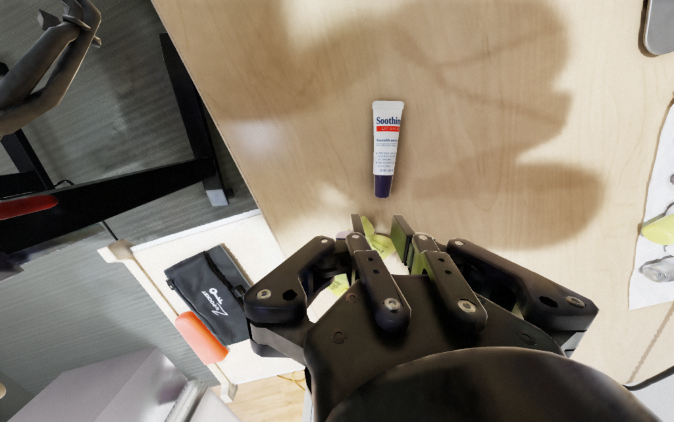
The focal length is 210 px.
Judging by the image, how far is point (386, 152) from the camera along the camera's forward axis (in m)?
0.186

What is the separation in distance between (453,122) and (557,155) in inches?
4.32

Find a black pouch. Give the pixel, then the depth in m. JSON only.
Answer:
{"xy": [222, 284], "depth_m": 0.328}

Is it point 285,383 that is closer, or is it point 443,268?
point 443,268

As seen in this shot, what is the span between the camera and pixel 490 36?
16.8 cm

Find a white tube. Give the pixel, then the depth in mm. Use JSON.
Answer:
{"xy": [390, 117], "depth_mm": 183}

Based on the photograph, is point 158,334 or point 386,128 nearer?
point 386,128

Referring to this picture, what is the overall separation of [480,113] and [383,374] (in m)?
0.224

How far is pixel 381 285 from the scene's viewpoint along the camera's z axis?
0.259 feet

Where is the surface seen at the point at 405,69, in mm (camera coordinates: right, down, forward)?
(57, -119, 177)

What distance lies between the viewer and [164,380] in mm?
1375

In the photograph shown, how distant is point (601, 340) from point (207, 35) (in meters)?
0.582

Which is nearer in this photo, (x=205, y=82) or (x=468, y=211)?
(x=205, y=82)

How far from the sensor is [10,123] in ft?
0.207

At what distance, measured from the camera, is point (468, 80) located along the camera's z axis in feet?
0.588

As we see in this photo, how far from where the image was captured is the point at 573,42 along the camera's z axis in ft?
0.556

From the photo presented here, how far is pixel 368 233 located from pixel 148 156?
1.184 m

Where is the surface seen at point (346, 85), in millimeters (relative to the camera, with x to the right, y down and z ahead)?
(8, -108, 181)

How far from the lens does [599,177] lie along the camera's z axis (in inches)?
8.21
